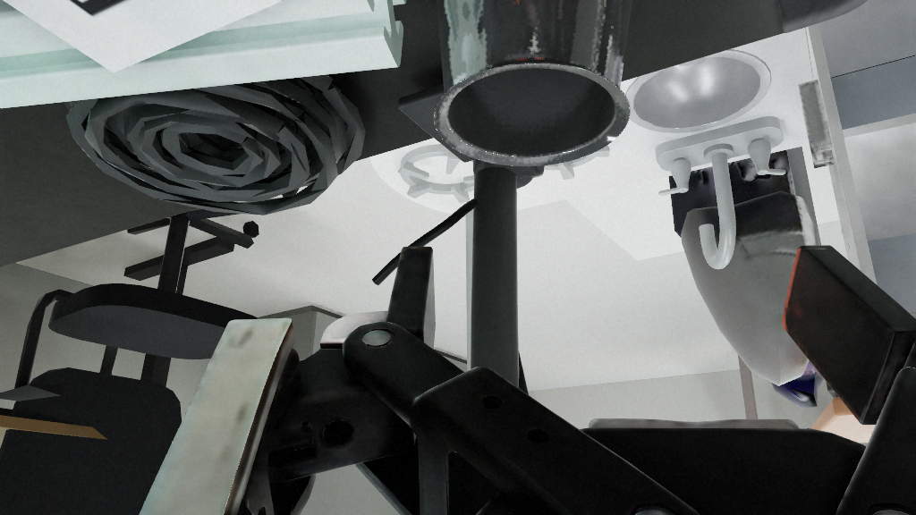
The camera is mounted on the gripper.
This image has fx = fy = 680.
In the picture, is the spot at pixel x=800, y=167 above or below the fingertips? Above
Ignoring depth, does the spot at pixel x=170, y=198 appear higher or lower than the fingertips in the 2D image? Higher
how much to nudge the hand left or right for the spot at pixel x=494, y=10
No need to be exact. Left by 0.03 metres
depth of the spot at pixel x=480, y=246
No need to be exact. Approx. 0.31 metres
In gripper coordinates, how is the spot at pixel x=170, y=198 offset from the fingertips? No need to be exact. Left by 0.18 metres / down by 0.04 metres / forward by 0.16 metres
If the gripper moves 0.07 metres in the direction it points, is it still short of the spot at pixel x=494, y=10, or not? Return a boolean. False
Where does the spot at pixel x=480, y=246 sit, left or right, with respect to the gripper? Left
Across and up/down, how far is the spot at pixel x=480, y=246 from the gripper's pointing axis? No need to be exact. Left by 0.03 metres / down by 0.05 metres
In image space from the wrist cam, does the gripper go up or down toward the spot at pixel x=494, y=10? Up
